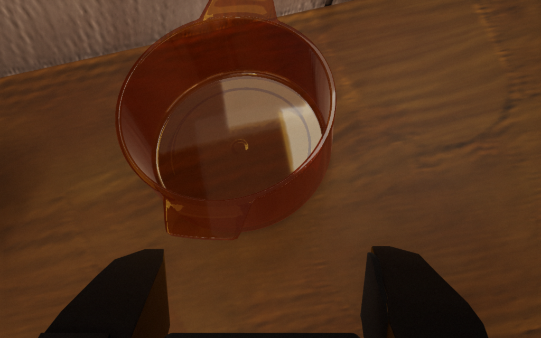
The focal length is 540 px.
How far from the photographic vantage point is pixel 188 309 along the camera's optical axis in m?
0.212

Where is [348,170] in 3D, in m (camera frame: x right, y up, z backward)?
(0.033, -0.001, -0.230)

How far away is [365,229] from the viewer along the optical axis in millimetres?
218

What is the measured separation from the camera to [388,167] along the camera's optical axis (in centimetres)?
22.9

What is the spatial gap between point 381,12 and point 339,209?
10.5 centimetres

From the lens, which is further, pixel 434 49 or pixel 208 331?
pixel 434 49

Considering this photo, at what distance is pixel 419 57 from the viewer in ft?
0.822

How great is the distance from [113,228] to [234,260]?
0.055 meters

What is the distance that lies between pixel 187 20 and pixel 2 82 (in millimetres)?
99

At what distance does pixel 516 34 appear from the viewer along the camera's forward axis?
25.0cm

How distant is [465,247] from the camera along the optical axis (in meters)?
0.211

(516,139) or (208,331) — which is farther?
(516,139)

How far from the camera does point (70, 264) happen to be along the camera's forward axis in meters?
0.226

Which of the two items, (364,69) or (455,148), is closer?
(455,148)

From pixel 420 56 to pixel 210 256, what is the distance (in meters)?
0.132

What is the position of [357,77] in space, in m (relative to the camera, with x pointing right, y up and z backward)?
(0.040, 0.042, -0.249)

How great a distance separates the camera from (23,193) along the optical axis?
24.3 centimetres
